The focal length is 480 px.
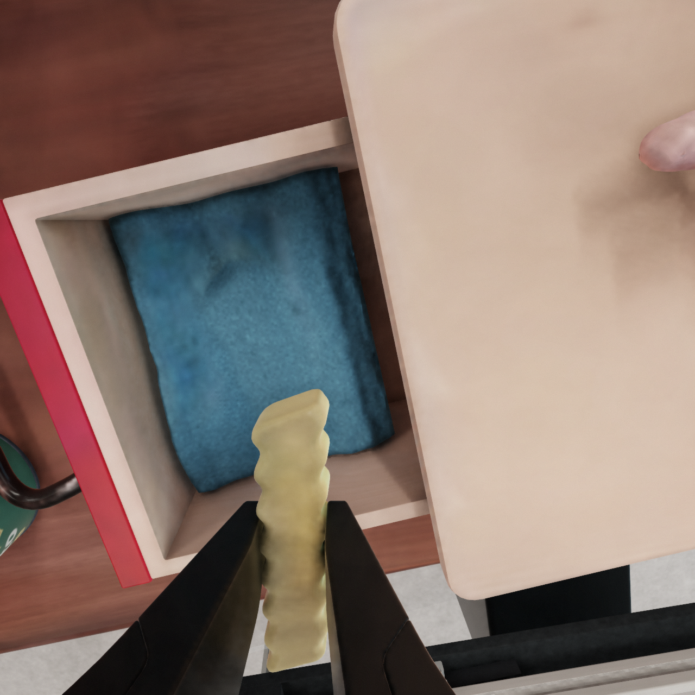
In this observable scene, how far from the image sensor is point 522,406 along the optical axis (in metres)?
0.121

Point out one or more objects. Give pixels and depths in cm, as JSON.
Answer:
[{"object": "blue cloth", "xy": [265, 334], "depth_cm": 17.4}]

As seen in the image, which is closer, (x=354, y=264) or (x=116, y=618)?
(x=354, y=264)

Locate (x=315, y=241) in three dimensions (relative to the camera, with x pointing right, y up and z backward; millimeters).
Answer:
(-11, 36, -166)

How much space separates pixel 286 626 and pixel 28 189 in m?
0.196

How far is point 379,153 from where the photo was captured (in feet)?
0.341

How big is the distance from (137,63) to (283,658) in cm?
20.8

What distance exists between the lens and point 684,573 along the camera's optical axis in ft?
3.645

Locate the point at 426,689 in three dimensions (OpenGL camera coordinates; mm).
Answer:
(10, -42, -59)

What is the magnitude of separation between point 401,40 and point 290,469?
0.089 m

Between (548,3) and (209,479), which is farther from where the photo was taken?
(209,479)

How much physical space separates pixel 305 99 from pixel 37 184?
0.377ft

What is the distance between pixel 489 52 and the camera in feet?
0.329

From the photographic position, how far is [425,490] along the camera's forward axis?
0.433 feet

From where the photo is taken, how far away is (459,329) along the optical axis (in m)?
0.115

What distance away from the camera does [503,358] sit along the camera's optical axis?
0.386 feet

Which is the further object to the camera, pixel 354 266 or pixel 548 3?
pixel 354 266

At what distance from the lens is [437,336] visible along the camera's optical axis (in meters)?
0.115
